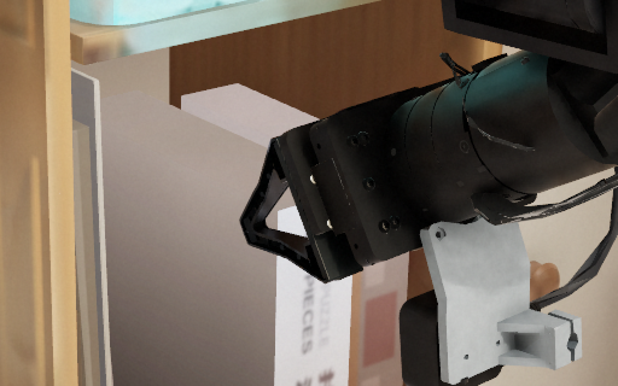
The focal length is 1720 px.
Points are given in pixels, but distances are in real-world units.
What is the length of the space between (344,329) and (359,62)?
6.04 inches

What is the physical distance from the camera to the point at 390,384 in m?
0.915

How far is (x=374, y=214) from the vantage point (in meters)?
0.724

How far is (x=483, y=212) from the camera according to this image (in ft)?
2.283

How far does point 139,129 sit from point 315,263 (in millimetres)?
183

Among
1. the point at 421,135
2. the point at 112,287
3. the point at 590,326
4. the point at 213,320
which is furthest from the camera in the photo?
the point at 590,326

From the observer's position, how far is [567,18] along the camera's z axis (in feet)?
2.050

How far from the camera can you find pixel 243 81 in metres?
1.007

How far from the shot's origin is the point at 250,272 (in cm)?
83.2

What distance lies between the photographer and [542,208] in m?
0.686

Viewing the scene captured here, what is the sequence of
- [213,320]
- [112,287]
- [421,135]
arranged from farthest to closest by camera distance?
[112,287] > [213,320] > [421,135]

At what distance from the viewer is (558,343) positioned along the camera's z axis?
0.741 m

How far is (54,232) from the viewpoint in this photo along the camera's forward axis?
0.713 m

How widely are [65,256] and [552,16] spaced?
0.230 m

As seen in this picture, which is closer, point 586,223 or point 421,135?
point 421,135

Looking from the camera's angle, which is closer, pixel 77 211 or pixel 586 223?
pixel 77 211

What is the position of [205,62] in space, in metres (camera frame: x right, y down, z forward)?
(-0.062, -0.078, 1.030)

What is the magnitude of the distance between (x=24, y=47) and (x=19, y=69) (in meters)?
0.011

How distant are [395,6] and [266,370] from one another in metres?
0.202

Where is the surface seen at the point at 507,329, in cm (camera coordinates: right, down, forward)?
(8.6, 5.9, 74.7)

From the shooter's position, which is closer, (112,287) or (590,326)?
(112,287)

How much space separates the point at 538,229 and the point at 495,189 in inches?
9.39

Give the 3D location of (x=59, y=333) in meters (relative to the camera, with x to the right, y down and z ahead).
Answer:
(-0.106, 0.060, 0.731)
